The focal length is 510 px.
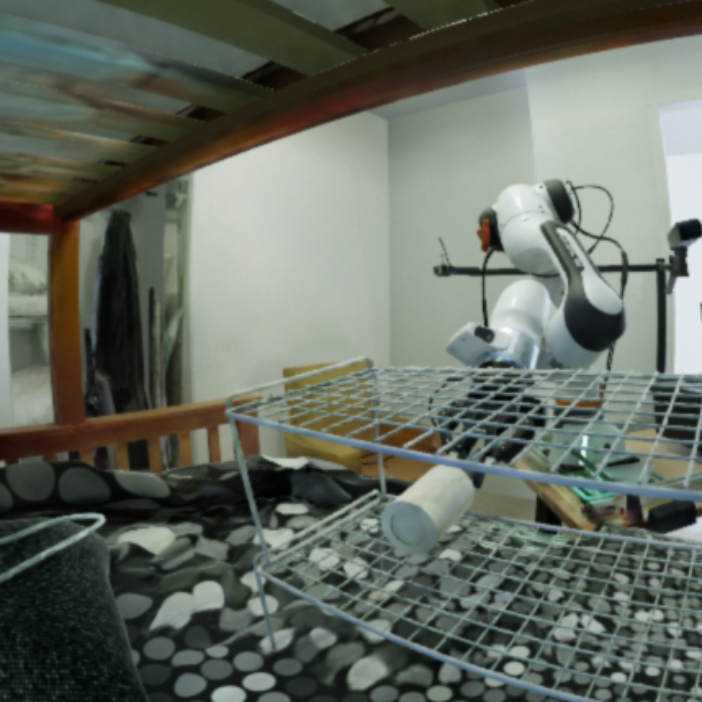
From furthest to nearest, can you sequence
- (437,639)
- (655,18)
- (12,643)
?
(437,639) > (12,643) > (655,18)

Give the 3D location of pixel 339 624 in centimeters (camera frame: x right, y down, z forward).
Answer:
(-1.8, 37.5, 62.9)

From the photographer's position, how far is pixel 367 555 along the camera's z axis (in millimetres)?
817

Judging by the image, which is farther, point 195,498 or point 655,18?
point 195,498

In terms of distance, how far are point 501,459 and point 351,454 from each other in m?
1.421

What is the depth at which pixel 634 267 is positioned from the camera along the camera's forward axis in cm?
149.0

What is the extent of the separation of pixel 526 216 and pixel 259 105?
1.745ft

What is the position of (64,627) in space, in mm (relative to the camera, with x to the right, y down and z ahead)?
(-303, 305, 432)

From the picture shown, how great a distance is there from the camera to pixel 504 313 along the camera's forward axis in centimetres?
73.2

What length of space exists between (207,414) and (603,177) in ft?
6.229

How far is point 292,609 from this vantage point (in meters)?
0.670

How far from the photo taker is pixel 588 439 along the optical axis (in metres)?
1.114

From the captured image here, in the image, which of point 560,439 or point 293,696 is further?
point 560,439

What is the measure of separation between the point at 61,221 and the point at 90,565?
0.822m

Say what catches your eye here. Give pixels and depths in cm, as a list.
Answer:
- clothes hanger (48, 552): 53.0 cm

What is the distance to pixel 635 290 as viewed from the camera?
6.403 feet

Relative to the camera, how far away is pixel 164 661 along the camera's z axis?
521mm

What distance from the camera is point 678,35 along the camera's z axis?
26.5 centimetres
